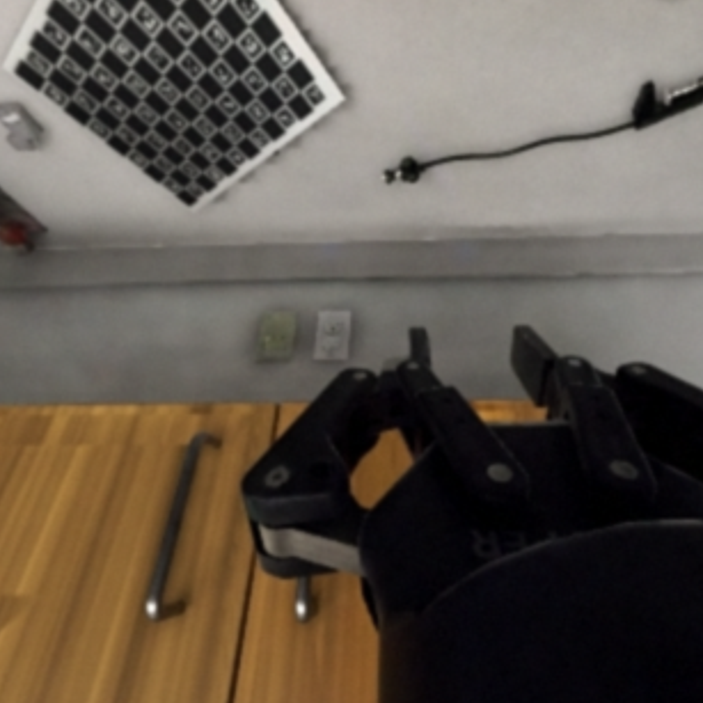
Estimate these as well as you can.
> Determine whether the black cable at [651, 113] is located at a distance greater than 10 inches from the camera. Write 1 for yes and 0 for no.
1
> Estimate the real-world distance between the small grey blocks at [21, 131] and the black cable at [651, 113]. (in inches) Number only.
38.8
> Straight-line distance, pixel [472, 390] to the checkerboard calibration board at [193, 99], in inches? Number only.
25.2
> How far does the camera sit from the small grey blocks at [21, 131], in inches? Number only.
25.4
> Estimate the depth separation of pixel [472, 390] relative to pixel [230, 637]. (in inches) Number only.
15.5
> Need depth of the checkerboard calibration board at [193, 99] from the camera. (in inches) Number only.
22.3
